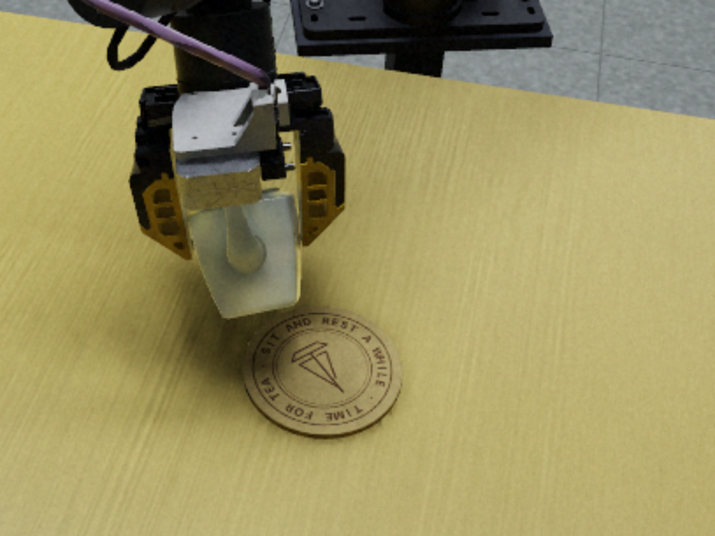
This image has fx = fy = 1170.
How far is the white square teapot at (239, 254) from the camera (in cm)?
66.4
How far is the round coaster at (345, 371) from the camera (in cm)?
70.2
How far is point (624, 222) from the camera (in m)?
0.806
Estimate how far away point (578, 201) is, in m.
0.820
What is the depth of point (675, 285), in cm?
76.4
